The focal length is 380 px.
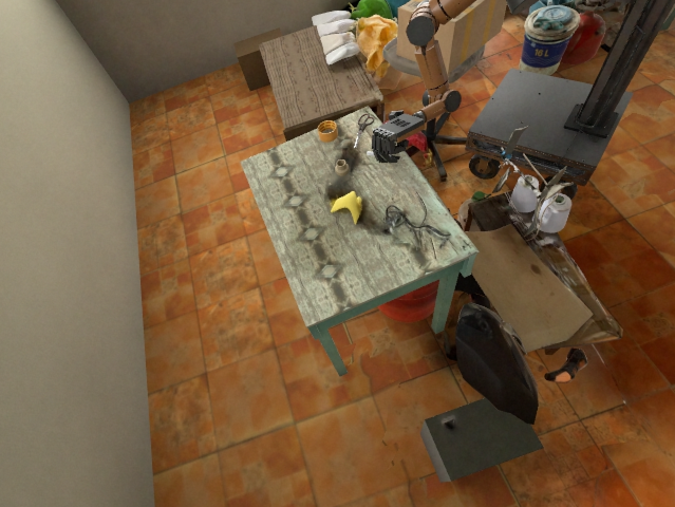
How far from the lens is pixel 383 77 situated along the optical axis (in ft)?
8.708

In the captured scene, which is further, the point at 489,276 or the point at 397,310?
the point at 397,310

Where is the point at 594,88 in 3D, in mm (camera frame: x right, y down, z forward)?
(1111, -713, 1768)

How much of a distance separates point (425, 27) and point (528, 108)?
99.4cm

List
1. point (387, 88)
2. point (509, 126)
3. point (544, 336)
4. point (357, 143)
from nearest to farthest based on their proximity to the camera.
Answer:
point (544, 336)
point (357, 143)
point (509, 126)
point (387, 88)

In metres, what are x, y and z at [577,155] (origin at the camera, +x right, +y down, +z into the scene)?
(1.107, -0.448, 1.866)

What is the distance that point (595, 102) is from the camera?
1.811 meters

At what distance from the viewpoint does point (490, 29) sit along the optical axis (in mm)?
1888

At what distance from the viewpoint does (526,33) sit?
8.597 feet

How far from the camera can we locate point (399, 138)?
1.383 metres

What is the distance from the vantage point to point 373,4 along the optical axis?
2.898 m

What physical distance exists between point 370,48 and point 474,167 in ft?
3.213

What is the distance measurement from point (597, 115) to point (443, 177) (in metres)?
0.774

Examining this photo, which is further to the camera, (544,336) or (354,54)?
(354,54)

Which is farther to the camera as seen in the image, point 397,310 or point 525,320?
point 397,310

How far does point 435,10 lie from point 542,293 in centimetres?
108.9

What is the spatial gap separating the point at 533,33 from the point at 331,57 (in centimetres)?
126.6

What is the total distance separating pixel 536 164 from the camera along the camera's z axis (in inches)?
78.47

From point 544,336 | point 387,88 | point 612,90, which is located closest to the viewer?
point 544,336

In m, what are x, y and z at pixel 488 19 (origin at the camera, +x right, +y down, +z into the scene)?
(0.678, -1.051, 1.827)

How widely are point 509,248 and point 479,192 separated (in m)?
0.383

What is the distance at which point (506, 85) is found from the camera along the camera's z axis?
2185 mm

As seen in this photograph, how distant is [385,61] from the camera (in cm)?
255.9
